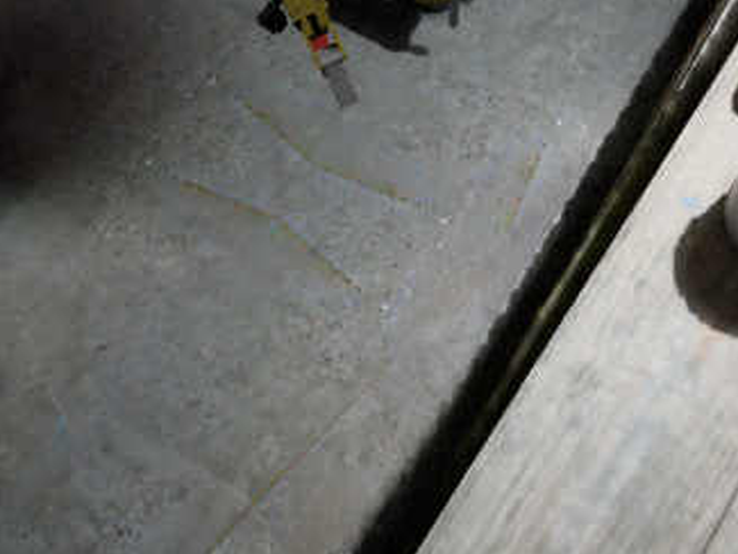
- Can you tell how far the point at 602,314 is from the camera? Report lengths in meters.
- 1.18 m
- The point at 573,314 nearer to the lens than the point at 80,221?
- Yes
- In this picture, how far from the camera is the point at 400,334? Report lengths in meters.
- 1.89 m
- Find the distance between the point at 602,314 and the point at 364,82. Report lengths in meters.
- 1.05 m
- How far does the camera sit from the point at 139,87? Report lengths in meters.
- 2.09 m
